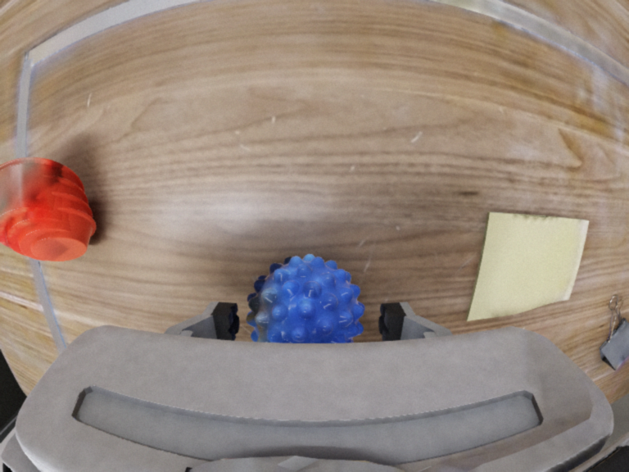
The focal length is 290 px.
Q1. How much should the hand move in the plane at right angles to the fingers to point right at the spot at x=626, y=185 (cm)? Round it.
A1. right: 30 centimetres; up: 9 centimetres

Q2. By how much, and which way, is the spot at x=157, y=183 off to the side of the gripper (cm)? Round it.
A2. left: 10 centimetres

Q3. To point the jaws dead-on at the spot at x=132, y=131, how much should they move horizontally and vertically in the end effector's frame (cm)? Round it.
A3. left: 12 centimetres; up: 11 centimetres

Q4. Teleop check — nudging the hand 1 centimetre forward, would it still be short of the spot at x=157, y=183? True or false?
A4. true

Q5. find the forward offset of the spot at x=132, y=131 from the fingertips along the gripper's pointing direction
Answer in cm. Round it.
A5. 3 centimetres

